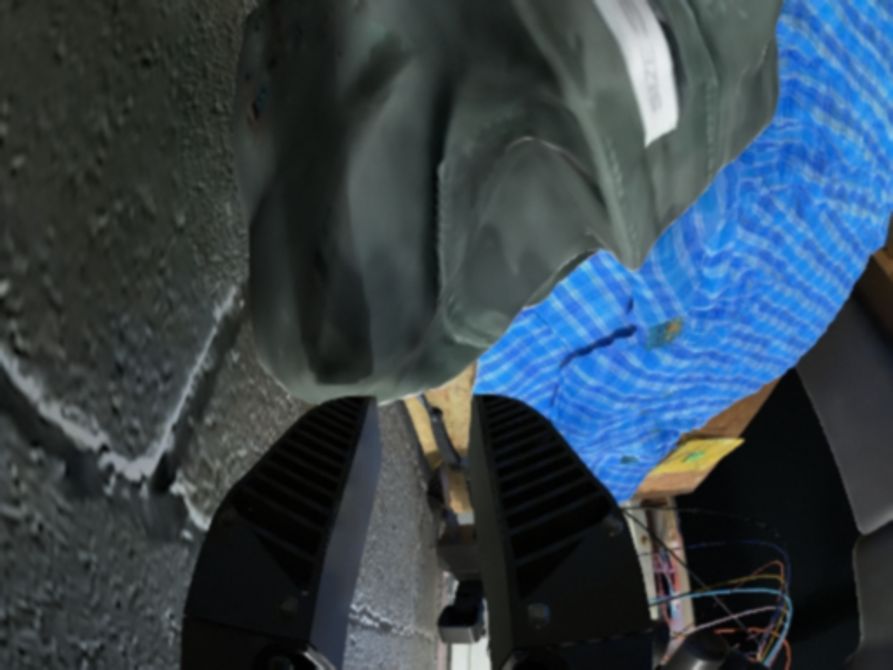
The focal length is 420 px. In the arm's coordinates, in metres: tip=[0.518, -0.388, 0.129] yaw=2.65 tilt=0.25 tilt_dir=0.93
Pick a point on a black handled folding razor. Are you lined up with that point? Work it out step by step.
Black handled folding razor: at (442, 433)
Going straight down, the gripper lands at: (432, 323)
Error right in the picture ≈ -0.005 m, ignoring height (the point only appears right of the landing spot because of the viewpoint)
Error up in the picture ≈ -0.315 m
Picture right, in the arm's axes = (cos(yaw), sin(yaw)) = (cos(2.65), sin(2.65)) = (-0.882, 0.472)
Picture up, in the arm's axes = (-sin(yaw), cos(yaw)) = (-0.472, -0.882)
Move = error right · picture right + error up · picture up = -0.005 · (-0.882, 0.472) + (-0.315) · (-0.472, -0.882) = (0.153, 0.275) m
Target = tip + move = (0.518, -0.388) + (0.153, 0.275) = (0.671, -0.113) m
Distance to move = √(0.153² + 0.275²) = 0.315 m
Lined up (within 0.02 m)? 0.315 ≥ 0.02, so no
